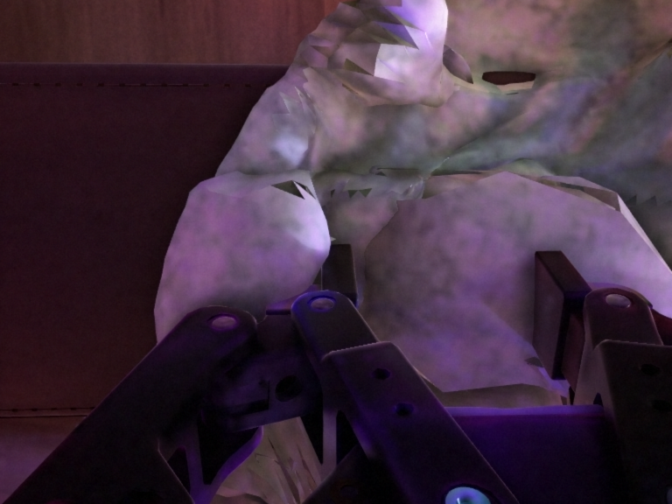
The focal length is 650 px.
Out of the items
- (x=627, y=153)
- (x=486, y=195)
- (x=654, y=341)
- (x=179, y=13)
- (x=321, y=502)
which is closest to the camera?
(x=321, y=502)

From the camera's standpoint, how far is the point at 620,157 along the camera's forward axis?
0.585 ft

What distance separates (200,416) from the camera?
128 mm

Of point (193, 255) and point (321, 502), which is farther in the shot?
point (193, 255)

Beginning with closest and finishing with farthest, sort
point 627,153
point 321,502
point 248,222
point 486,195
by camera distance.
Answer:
point 321,502 < point 248,222 < point 486,195 < point 627,153

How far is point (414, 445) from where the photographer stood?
0.08 metres

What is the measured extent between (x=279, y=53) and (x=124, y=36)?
0.637 ft

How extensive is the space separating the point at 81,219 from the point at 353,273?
82 mm

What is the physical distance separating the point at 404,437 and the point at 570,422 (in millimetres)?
29

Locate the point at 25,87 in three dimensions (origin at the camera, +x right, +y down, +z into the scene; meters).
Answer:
(-0.082, -0.044, 0.173)

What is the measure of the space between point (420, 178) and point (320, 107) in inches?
1.19

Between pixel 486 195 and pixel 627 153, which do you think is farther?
pixel 627 153

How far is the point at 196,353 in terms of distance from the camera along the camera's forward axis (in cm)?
10.9

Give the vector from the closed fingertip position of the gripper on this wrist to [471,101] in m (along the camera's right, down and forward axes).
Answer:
(0.012, -0.042, 0.003)

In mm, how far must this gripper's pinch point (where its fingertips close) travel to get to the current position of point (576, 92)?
60

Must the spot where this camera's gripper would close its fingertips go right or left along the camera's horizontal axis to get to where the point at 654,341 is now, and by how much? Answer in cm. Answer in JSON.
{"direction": "right", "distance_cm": 3.1}

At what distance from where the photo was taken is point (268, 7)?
2.695 feet

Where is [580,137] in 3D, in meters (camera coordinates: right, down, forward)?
(0.068, -0.032, 0.180)

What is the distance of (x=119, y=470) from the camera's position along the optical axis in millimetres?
84

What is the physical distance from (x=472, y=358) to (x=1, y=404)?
135 mm

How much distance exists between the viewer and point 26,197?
17.7 cm

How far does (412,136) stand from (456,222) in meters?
0.03

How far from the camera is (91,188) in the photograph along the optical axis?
0.18 metres

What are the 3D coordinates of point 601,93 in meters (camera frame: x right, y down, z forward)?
(0.073, -0.043, 0.179)

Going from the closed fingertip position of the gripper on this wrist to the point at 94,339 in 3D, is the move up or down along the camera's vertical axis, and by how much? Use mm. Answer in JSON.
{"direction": "down", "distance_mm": 23}

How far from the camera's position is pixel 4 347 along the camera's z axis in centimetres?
18.5

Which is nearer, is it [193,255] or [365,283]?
[193,255]
